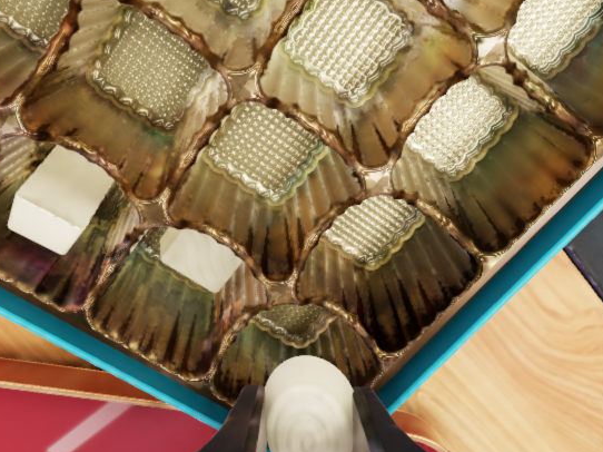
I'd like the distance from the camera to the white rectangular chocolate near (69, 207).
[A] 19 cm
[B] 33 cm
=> A
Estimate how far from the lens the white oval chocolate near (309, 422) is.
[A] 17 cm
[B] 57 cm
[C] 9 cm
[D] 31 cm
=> A
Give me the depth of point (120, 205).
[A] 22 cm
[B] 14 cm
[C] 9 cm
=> A
